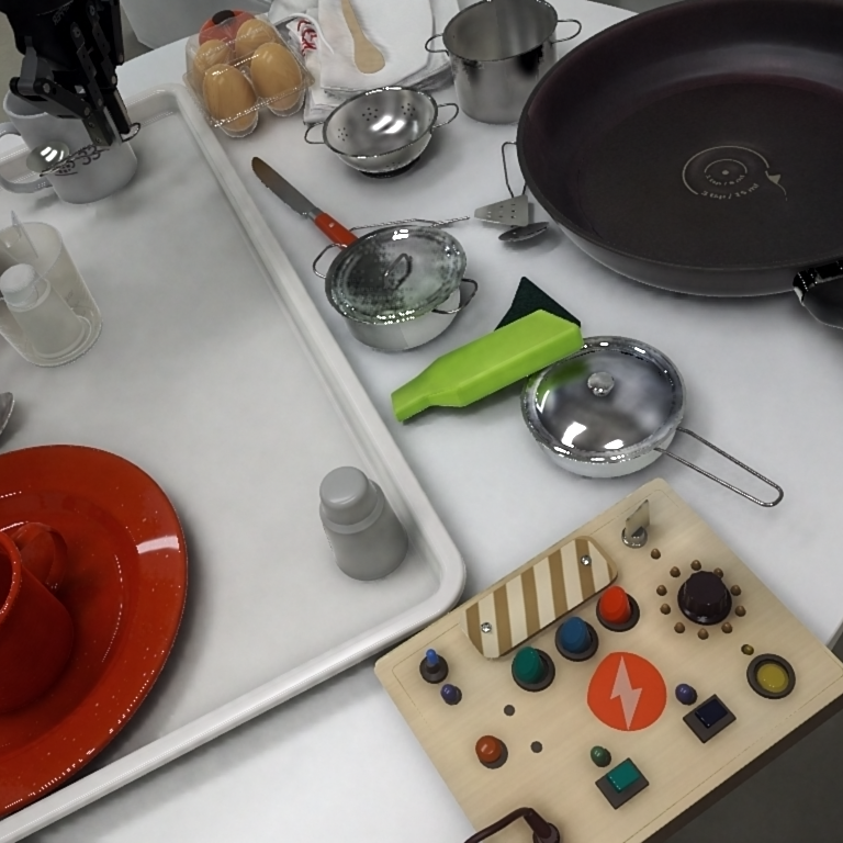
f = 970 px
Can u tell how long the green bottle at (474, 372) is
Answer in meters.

Lengthwise, the green bottle at (474, 372) comes in at around 0.130 metres.

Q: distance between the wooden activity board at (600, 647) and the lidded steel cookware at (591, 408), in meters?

The 3D distance between the wooden activity board at (600, 647) and the lidded steel cookware at (591, 408) comes to 0.152 metres.

